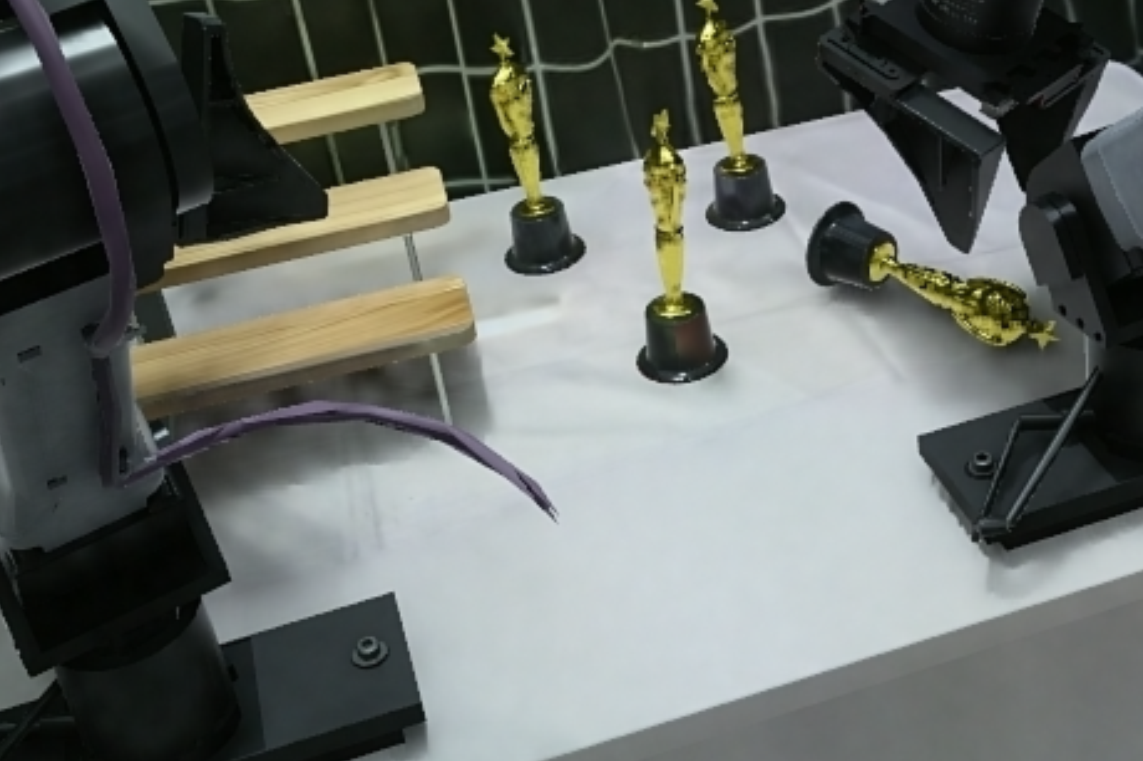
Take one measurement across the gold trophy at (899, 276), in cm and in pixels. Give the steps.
Real span ~ 12.8 cm
Edges: (812, 232), (1018, 337)
Span in the image = sqrt((1018 - 812)**2 + (337 - 232)**2) = 231 px
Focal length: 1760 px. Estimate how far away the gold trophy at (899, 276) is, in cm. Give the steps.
Distance = focal length * real span / span in the image = 1760 * 12.8 / 231 = 97.5 cm
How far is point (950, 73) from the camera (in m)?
0.816
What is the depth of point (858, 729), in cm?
73.2
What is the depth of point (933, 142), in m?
0.845
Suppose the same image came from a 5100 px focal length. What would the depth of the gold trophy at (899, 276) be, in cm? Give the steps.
Distance = focal length * real span / span in the image = 5100 * 12.8 / 231 = 282.6 cm
